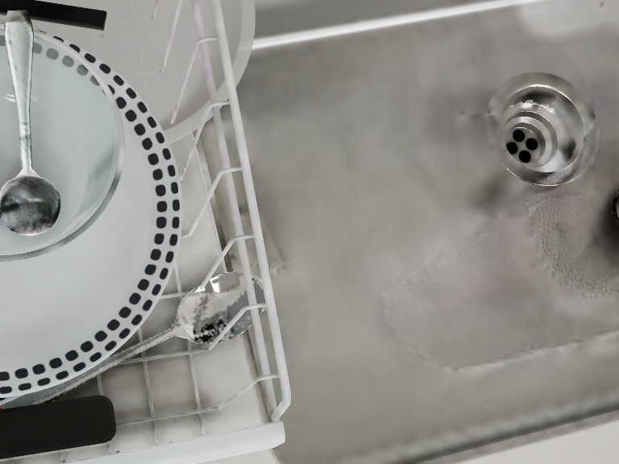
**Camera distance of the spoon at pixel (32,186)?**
33.0 inches

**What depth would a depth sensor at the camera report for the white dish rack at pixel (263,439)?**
31.3 inches

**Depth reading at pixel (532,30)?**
47.8 inches

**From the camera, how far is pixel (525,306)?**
45.1 inches

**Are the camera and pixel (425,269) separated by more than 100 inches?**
no

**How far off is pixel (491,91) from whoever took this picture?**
47.0 inches

